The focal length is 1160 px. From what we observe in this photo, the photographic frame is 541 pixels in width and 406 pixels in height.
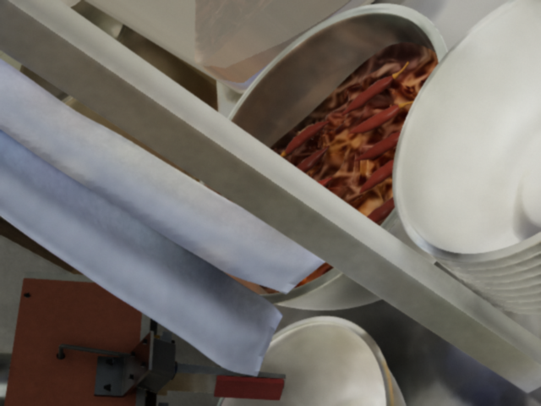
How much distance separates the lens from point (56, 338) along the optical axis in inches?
28.31

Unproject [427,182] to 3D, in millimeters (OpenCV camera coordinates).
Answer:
(90, -12, 671)

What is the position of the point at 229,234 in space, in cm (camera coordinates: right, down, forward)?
(-2.3, 1.8, 65.3)

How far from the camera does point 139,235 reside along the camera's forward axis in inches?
23.56

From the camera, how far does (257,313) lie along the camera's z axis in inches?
26.76

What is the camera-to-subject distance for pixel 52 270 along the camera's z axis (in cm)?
130.8

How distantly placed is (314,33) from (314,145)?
0.085 m

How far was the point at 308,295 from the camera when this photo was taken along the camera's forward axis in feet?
2.490

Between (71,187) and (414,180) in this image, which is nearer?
(71,187)

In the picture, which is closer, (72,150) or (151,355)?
(72,150)

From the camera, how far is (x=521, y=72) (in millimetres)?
682

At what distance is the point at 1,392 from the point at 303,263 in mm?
196

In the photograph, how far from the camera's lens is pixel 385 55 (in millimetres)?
865

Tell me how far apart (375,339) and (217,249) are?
0.200 metres

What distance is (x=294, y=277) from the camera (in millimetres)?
707

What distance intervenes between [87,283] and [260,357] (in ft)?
0.428

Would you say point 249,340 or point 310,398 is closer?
point 249,340
